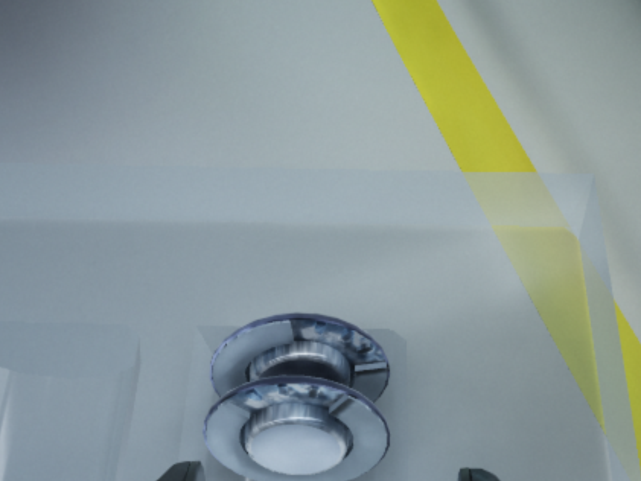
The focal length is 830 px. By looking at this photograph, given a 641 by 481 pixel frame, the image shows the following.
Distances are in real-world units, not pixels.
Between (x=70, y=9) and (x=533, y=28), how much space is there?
123 millimetres

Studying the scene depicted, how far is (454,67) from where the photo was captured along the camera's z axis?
8.23 inches

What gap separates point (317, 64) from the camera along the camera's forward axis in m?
0.211

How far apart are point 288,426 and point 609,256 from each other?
0.086 metres

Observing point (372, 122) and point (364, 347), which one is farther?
point (372, 122)

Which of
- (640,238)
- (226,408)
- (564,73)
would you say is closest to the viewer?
(226,408)

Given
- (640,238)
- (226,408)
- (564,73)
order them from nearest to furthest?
(226,408), (640,238), (564,73)

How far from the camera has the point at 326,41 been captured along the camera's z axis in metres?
0.215

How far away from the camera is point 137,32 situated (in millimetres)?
218

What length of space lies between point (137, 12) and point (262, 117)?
0.164ft

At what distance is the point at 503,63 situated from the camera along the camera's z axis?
210 mm

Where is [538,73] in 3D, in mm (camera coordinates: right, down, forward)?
(55, -42, 207)

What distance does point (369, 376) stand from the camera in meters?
0.148

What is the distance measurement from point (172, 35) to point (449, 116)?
7.6 centimetres

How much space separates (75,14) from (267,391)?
0.440 ft

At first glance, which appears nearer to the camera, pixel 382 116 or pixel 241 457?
pixel 241 457

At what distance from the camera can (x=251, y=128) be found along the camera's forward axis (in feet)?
0.660

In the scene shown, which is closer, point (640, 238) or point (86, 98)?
point (640, 238)

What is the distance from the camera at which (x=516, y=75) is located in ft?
0.680

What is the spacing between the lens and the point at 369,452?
14.5 centimetres

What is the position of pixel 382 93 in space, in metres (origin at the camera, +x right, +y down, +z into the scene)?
(0.016, -0.037, 0.206)

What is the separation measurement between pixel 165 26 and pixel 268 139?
1.86 inches

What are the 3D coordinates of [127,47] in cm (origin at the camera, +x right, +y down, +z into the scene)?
(-5.0, -5.0, 21.6)
